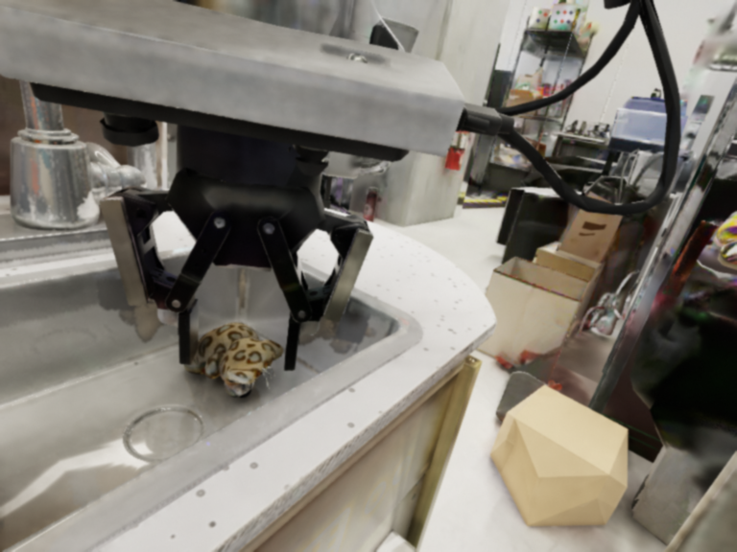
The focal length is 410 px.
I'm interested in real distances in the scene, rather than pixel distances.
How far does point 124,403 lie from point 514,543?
780mm

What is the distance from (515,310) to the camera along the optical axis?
1.293 meters

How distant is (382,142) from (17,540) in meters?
0.216

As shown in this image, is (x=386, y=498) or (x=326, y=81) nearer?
(x=326, y=81)

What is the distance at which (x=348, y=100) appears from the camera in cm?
12.3

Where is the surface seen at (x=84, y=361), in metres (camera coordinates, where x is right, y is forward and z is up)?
(-0.178, 0.258, -0.054)

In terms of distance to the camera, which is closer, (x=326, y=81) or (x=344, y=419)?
(x=326, y=81)

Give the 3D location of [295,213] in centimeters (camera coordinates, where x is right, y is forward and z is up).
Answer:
(-4.0, 22.4, 3.4)

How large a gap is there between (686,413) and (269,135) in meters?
0.901

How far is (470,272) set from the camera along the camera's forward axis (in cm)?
213.6

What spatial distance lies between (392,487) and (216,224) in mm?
175

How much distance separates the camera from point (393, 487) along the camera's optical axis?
0.769 feet

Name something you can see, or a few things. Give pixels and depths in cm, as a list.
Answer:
- leopard print plush toy [241,343]: 26.0 cm
- tan polyhedron [585,469]: 73.2 cm

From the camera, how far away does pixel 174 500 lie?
126 mm

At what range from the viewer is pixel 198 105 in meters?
0.122

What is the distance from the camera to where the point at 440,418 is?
0.261 meters

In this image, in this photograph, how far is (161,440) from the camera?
0.760ft

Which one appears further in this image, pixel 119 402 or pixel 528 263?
pixel 528 263
